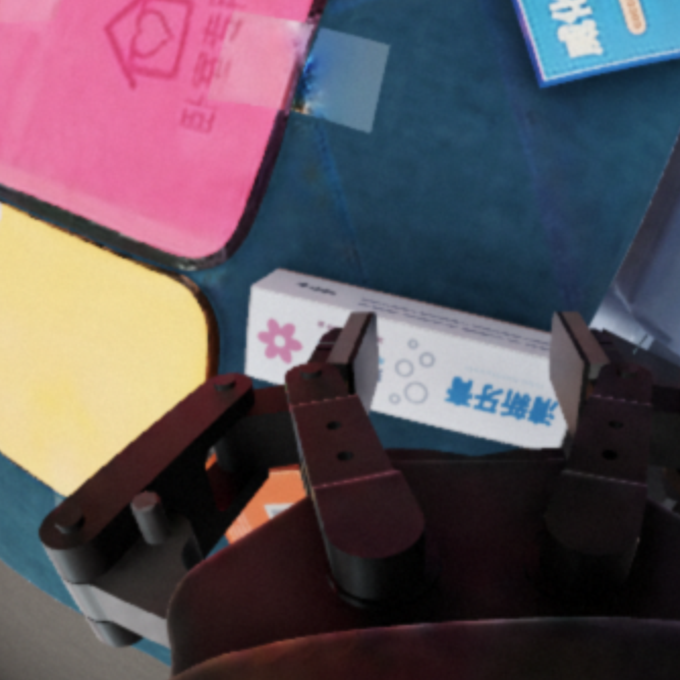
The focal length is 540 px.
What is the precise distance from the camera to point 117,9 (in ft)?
0.983

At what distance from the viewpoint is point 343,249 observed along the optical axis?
318 mm

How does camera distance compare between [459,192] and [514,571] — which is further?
[459,192]

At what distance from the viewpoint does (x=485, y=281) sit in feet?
0.980

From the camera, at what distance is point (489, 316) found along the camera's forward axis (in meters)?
0.306

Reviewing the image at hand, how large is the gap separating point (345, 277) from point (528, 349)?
0.118 meters

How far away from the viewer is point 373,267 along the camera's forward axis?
31.6 centimetres

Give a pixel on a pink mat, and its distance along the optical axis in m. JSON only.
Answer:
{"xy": [129, 25], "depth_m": 0.302}

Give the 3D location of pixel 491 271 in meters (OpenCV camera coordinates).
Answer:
(0.086, -0.039, 0.295)

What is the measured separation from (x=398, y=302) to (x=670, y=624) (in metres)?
0.284

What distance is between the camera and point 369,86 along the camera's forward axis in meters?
0.277

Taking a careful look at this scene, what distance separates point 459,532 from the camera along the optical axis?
0.069m

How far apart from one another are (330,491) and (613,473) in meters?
0.039

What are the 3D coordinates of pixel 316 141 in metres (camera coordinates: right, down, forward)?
(-0.016, -0.115, 0.298)

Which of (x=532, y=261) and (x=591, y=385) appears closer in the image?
(x=591, y=385)

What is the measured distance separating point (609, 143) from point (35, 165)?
1.330 ft

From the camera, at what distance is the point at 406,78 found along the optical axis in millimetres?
269

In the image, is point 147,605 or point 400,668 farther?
point 147,605
